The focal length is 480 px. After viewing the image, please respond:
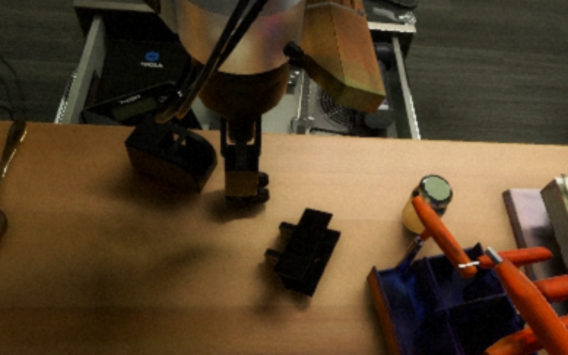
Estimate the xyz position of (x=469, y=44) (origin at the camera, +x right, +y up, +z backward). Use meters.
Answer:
(0.849, 0.607, -2.114)

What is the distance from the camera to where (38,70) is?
1.834 metres

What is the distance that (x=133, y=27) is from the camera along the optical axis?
0.816 m

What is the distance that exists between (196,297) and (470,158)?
36.3 centimetres

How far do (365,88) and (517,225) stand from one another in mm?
310

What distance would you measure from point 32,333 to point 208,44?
1.023ft

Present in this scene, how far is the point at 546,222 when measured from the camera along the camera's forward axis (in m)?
0.524

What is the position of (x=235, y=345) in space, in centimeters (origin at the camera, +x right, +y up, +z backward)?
(-4.3, -15.3, -44.8)

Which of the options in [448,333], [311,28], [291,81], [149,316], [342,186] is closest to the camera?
[311,28]

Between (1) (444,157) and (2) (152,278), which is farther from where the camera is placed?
(1) (444,157)

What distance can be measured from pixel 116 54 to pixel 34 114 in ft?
3.607

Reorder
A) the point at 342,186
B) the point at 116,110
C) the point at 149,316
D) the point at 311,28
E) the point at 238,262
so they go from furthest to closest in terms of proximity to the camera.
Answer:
the point at 116,110
the point at 342,186
the point at 238,262
the point at 149,316
the point at 311,28

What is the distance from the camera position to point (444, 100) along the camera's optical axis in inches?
75.45

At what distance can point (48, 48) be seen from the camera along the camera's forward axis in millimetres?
1897

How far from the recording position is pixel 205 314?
1.513 ft

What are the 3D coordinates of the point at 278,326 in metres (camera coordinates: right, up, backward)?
(-0.004, -0.140, -0.459)

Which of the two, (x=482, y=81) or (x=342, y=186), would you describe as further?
(x=482, y=81)

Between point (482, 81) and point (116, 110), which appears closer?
point (116, 110)

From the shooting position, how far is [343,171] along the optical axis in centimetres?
55.9

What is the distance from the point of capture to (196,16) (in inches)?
11.51

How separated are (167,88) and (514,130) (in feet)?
5.142

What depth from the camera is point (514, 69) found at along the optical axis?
2050 mm

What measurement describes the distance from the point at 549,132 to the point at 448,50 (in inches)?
21.90
